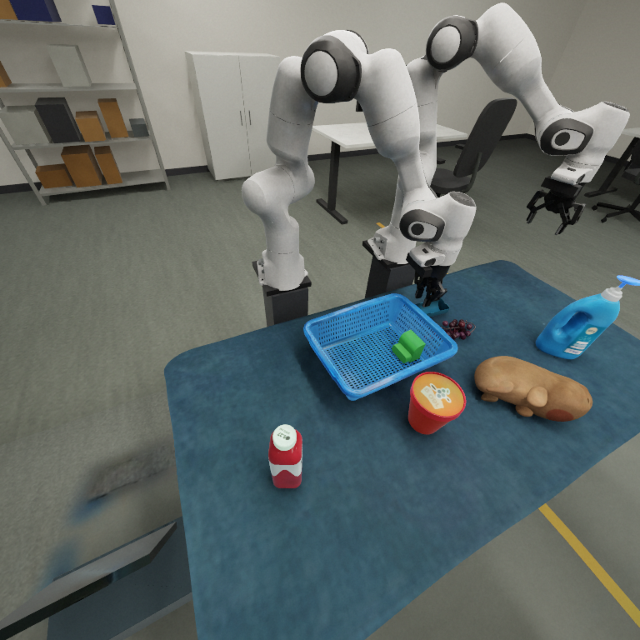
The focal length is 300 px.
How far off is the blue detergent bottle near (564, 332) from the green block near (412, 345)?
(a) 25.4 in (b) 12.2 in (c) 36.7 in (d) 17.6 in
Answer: d
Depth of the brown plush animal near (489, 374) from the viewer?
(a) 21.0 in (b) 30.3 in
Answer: b
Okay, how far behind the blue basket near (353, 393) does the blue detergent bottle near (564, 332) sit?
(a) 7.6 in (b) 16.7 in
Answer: a
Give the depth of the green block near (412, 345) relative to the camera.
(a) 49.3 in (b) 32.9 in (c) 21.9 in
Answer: b
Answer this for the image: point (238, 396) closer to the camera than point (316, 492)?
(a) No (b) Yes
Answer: a
